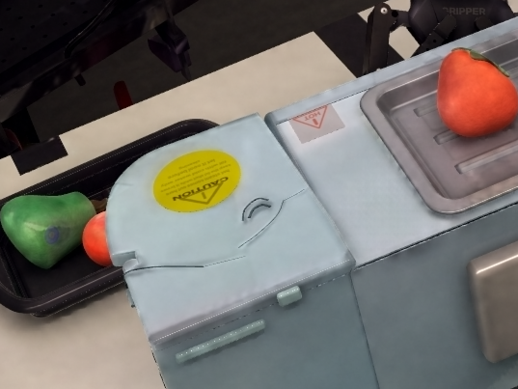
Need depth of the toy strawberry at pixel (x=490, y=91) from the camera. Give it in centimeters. 96.1
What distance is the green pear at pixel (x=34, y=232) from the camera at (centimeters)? 120.6
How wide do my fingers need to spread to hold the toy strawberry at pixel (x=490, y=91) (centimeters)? 5.4
